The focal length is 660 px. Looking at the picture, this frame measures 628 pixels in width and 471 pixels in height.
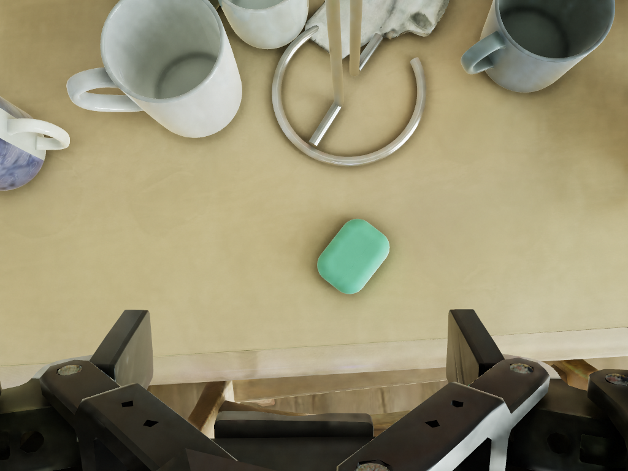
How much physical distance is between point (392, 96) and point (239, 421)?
1.610 feet

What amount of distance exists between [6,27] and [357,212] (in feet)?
1.192

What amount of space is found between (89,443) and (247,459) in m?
0.031

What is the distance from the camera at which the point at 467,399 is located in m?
0.122

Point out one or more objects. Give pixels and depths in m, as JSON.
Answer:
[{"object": "green rounded block", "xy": [351, 251], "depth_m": 0.547}, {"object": "metal paper towel holder", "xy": [290, 135], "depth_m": 0.574}, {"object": "tall white mug", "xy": [139, 45], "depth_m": 0.528}]

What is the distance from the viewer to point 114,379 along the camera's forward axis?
0.153 meters

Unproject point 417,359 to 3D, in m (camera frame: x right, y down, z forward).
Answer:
(0.087, 0.105, 0.558)

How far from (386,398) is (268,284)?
0.814 meters

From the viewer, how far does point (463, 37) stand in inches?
23.05

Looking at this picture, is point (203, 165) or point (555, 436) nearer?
point (555, 436)

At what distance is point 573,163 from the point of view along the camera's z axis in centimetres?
56.9

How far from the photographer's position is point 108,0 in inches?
23.76

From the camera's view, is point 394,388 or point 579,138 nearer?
point 579,138

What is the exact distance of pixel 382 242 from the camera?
0.547 m

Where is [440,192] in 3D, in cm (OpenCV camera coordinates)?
(10.9, -3.7, 57.1)

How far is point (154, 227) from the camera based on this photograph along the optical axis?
0.579 m

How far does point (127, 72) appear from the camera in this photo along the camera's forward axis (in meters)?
0.517
